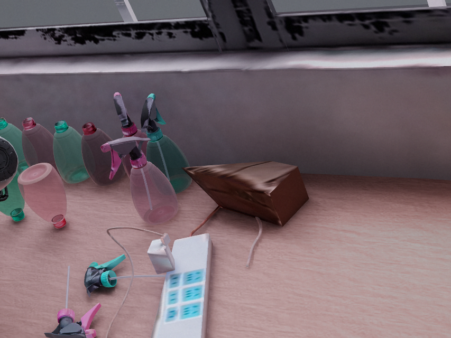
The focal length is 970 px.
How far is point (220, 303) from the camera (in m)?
1.65
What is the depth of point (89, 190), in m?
2.07
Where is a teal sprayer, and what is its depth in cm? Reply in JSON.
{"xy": [92, 282], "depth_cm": 177.2}
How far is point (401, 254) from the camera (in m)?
1.62
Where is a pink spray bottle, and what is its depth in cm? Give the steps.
Pixel: (160, 209)
Opposite edges: (141, 166), (164, 222)
Size in pixels = sqrt((164 - 141)^2 + (222 - 166)^2) = 61 px
Real size ≈ 12.3 cm
Distance = focal length * real size / size in pixels = 970 * 12.3 / 61 = 195.6 cm
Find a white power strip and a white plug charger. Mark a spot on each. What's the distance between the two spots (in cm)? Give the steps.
White power strip: at (178, 320), depth ≈ 160.1 cm
White plug charger: at (165, 260), depth ≈ 170.2 cm
Difference in the image plane ≈ 9.5 cm
Depth difference = 170.2 - 160.1 = 10.1 cm
Distance = sqrt(difference in the image plane^2 + depth difference^2) = sqrt(9.5^2 + 10.1^2) = 13.9 cm
